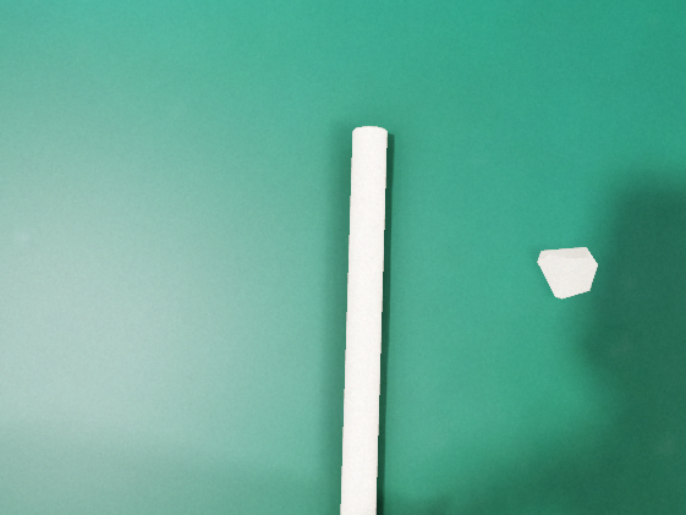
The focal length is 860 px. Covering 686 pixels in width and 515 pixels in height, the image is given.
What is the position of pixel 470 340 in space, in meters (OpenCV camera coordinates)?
(0.017, 0.011, 0.117)

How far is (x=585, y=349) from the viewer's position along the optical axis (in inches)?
4.59

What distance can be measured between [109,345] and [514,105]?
2.53 inches

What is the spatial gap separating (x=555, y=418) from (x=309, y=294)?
37 mm

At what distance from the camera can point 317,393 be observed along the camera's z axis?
0.117 meters

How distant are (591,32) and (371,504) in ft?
0.228

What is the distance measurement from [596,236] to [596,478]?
0.032 metres

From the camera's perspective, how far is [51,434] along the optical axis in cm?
11.7

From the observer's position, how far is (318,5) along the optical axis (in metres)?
0.121

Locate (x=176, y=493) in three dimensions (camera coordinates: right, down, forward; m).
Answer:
(-0.023, 0.032, 0.116)

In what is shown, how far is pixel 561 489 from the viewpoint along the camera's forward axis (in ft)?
0.378

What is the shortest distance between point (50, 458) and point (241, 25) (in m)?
0.066

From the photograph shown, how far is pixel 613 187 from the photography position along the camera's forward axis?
118 mm

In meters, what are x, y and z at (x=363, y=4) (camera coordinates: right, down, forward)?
(0.003, -0.035, 0.120)

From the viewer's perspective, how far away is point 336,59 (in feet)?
0.394

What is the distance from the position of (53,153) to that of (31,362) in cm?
2.9

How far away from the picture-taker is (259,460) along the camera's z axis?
0.116 meters

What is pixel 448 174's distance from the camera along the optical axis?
11.9cm
